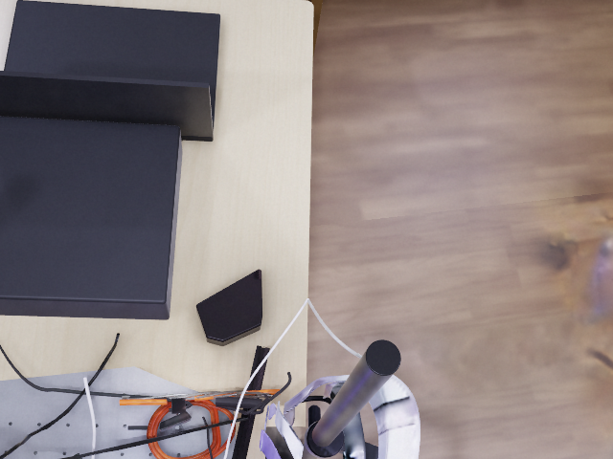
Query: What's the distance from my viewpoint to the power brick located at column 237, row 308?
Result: 48.1 in.
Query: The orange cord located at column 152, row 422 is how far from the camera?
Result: 45.1 in.
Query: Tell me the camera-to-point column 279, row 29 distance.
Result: 58.1 in.
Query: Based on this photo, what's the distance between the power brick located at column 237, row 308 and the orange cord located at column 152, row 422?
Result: 8.2 in.
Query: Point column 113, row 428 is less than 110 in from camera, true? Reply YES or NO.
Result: YES.
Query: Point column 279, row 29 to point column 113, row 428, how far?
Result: 30.3 in.
